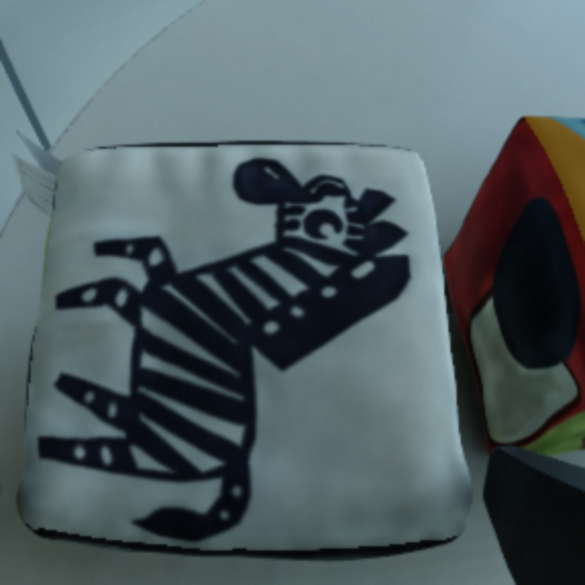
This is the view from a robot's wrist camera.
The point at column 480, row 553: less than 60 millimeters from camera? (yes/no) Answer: no
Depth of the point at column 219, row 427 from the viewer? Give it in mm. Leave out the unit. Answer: 77
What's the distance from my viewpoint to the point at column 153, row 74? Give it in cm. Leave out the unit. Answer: 22.3
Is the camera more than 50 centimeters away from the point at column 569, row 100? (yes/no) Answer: no
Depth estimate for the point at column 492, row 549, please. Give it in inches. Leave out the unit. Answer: 5.6
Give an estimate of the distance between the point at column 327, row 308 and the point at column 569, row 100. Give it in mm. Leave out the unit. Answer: 234
